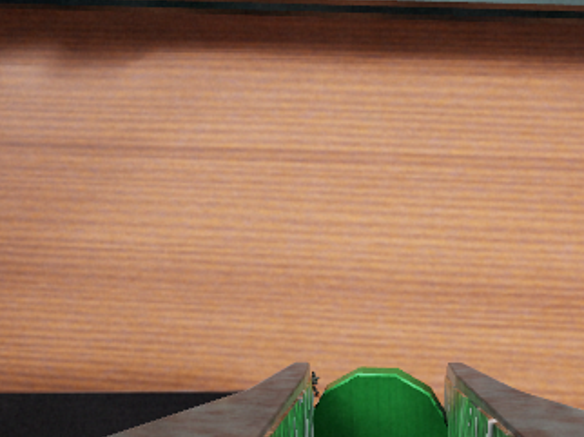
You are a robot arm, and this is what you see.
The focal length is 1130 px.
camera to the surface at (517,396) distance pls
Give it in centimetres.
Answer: 15.5 centimeters.
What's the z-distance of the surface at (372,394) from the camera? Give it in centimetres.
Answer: 18.9 centimeters.
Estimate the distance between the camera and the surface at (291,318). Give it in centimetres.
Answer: 27.6 centimeters.
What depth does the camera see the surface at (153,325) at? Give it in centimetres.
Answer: 28.2 centimeters.
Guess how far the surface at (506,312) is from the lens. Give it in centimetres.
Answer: 26.8 centimeters.
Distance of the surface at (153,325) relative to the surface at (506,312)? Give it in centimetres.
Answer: 8.6 centimeters.
